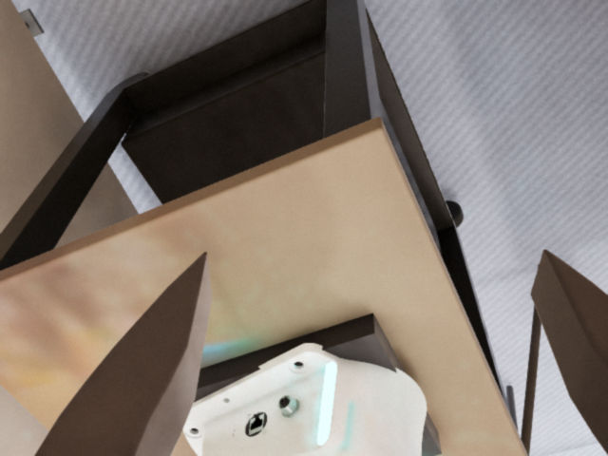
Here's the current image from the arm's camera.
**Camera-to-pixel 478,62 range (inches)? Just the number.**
39.4

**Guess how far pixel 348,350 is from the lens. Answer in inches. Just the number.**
20.8

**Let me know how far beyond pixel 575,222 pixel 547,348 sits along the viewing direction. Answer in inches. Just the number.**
7.0

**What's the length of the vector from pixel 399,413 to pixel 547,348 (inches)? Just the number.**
36.9

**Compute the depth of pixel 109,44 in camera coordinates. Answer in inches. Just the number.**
39.6

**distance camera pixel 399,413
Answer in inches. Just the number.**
20.4

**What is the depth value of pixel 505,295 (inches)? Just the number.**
49.8

